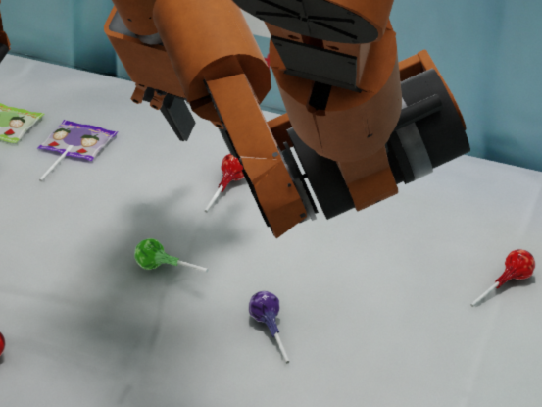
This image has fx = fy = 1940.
Give me the range from the camera to the green flat wrapped lollipop at pixel [6, 129].
1.85 m
Let me know the depth of the green round lollipop at pixel [152, 253].
1.66 m
Compute the norm of the vector from the purple round lollipop at pixel [261, 304] to the spot at [366, 29].
0.74 m
Work out how far the purple round lollipop at pixel [261, 304] is from the camera's viewpoint.
1.60 m
How far back from the lens is the purple flat wrapped lollipop at pixel [94, 137]?
1.84 m
How much distance separates the camera from the spot at [366, 29]?
0.87 m
Now find how far the green round lollipop at pixel [152, 253] is from the spot at [454, 150].
0.48 m
